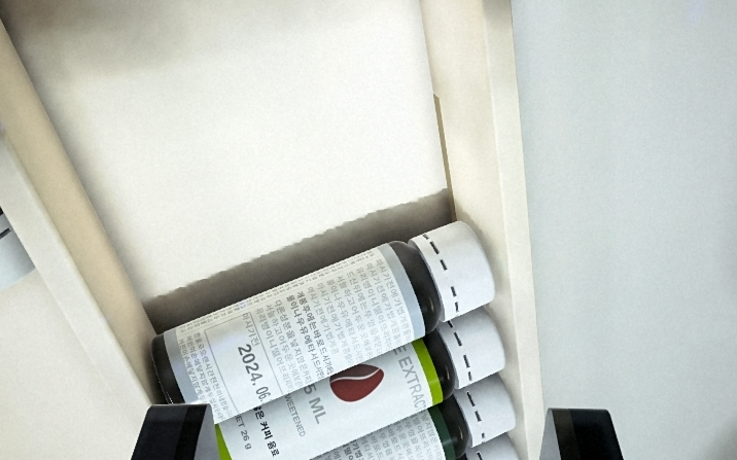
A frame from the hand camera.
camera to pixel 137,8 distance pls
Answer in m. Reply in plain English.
That's 0.156 metres.

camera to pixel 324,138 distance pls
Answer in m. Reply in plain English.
That's 0.184 metres.

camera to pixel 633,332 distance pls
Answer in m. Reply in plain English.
That's 0.259 metres.

